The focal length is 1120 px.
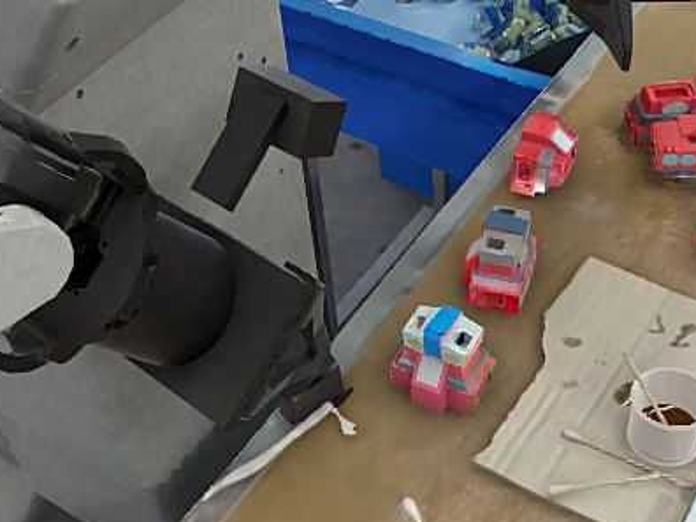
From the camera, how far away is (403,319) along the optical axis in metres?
0.64

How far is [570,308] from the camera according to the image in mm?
625

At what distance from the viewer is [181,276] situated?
0.41 meters

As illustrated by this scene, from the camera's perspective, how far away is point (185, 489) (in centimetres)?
67.1

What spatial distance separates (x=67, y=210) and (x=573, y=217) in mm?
408

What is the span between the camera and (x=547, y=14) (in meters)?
1.23

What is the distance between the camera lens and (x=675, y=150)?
2.210 ft

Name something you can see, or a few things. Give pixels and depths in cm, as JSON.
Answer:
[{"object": "red block", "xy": [674, 159], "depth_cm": 67.7}]

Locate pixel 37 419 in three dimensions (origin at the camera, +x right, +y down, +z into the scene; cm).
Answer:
(-18.2, 9.3, 65.0)

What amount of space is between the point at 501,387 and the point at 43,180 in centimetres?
32.9

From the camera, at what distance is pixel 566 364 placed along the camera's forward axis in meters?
0.60

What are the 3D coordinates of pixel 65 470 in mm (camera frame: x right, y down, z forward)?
(-182, 135, 716)

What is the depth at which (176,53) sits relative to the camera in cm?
52.0
